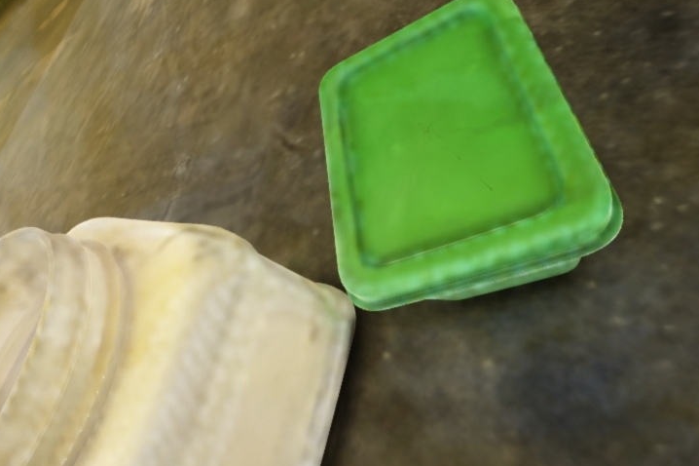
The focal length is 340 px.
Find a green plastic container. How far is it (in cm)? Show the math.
Position in the image: (420, 176)
Edges: (333, 225), (568, 102)
Span in the image = √((568 − 333)² + (225 − 102)²) = 265 px
True span ≈ 8.0 cm
Depth = focal length × true span / span in the image = 340 × 8.0 / 265 = 10.3 cm
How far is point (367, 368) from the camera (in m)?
0.163
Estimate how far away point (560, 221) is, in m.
0.085
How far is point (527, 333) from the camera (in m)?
0.139
